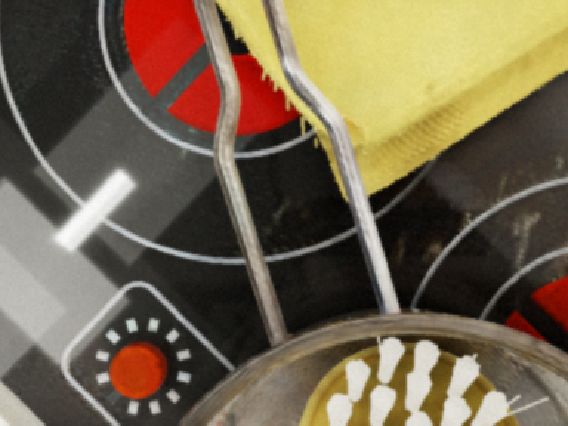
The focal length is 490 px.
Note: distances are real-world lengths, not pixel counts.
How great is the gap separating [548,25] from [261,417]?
0.335 feet

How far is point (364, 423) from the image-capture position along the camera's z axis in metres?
0.092

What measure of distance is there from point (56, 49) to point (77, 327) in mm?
63

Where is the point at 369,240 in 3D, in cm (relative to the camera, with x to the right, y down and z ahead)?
(1.4, 0.4, 7.9)

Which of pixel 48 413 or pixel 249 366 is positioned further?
pixel 48 413

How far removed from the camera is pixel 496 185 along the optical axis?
0.105 meters

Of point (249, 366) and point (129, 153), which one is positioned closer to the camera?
point (249, 366)

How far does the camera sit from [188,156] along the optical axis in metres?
0.112

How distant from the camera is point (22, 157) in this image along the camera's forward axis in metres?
0.116

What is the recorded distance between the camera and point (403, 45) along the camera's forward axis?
0.098 meters

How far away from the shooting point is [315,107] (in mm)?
79

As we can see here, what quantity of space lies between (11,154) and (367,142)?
0.080m

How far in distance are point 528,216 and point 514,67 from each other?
0.032m

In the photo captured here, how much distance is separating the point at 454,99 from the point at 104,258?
0.084m

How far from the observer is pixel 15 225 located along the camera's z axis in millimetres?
117

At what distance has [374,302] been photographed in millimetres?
109

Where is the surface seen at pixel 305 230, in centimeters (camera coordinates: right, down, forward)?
(0.5, 0.4, 11.0)

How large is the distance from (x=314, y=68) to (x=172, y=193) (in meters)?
0.042

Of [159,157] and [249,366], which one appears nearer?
[249,366]

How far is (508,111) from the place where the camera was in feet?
0.341

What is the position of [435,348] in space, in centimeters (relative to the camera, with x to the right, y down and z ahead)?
(2.6, 2.4, 8.4)
